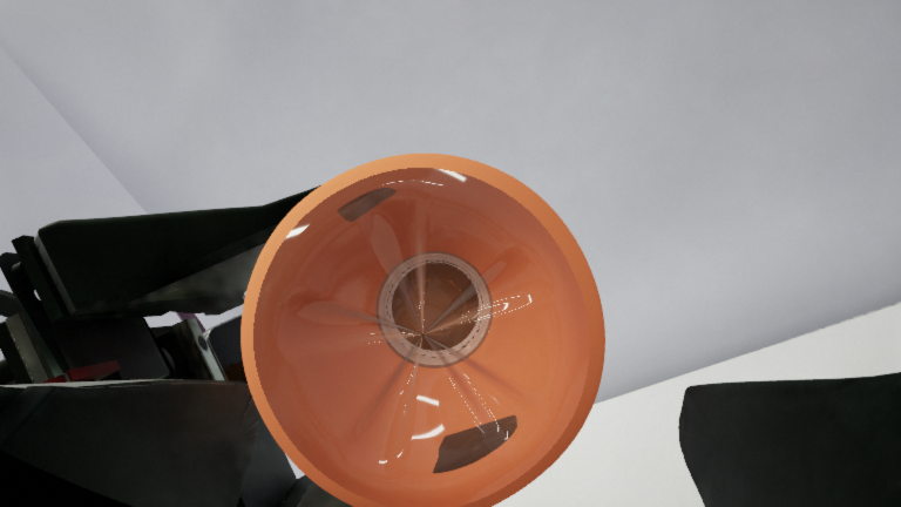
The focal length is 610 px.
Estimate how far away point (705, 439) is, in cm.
11.0
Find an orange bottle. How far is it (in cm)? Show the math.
Location: (356, 357)
Edges: (240, 329), (605, 329)
Size in the image = 605 - 240 = 365 px
Actual size ≈ 6.0 cm
Depth = focal length × actual size / size in the image = 610 × 6.0 / 365 = 10.0 cm
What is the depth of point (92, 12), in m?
0.684
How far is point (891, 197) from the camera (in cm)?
46.4
